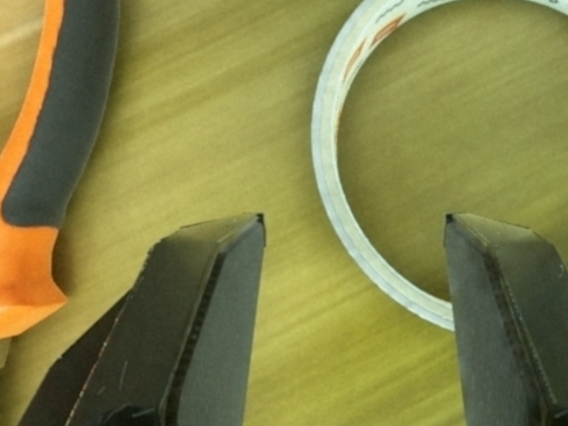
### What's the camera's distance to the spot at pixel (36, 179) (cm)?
14.2 centimeters.

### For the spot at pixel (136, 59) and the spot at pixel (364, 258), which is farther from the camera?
The spot at pixel (136, 59).

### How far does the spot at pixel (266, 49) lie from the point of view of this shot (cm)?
16.0 centimeters.

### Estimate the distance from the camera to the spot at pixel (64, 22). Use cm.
14.2 centimeters.

